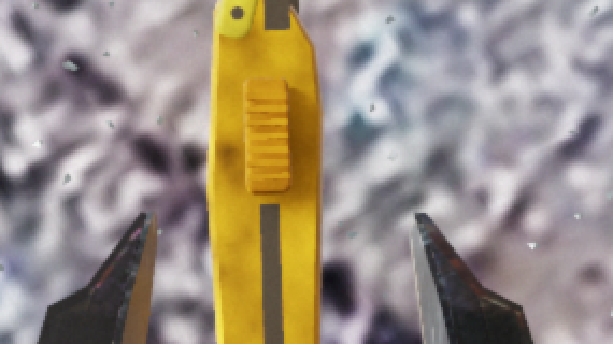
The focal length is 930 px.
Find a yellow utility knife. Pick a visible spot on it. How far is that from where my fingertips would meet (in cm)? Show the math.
Where the fingertips would meet: at (283, 218), depth ≈ 17.7 cm
Yellow utility knife: at (244, 203), depth ≈ 20.7 cm
Forward = object depth - fingertip depth = 20.7 - 17.7 = 3.0 cm
Right of the fingertips ≈ -0.8 cm
Down from the fingertips ≈ -0.2 cm
Straight-line distance = sqrt(forward^2 + right^2 + down^2) = sqrt(3.0^2 + (-0.8)^2 + (-0.2)^2) = 3.1 cm
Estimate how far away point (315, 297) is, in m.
0.204
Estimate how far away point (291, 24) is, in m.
0.214
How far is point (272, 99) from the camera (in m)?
0.206
